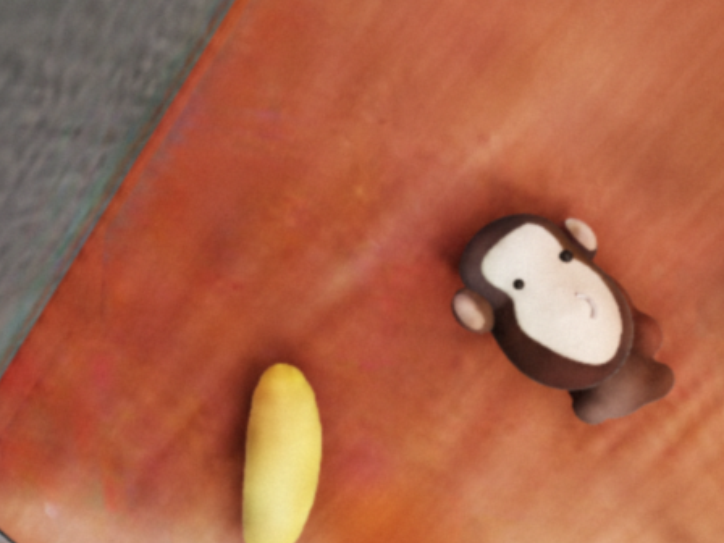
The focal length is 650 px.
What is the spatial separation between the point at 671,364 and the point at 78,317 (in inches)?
7.23

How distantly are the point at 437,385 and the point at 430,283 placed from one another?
0.103 feet

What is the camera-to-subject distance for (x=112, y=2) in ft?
0.459

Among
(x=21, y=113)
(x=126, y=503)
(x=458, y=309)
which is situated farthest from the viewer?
(x=126, y=503)

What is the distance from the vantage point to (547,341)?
6.30 inches

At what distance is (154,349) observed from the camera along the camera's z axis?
0.209m

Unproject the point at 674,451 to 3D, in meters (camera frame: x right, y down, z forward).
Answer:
(0.089, 0.052, 0.195)

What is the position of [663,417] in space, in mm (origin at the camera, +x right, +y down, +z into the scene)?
(86, 42, 194)

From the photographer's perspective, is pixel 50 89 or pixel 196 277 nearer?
pixel 50 89

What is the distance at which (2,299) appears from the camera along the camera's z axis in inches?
7.31

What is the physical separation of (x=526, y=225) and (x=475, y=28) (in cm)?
5.9

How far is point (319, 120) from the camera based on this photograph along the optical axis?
0.192 meters

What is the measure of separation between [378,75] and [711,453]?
0.473 feet

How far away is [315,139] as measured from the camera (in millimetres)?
193

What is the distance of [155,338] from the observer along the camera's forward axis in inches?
8.19

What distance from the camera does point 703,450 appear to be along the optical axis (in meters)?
0.194

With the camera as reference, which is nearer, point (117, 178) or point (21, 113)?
point (21, 113)
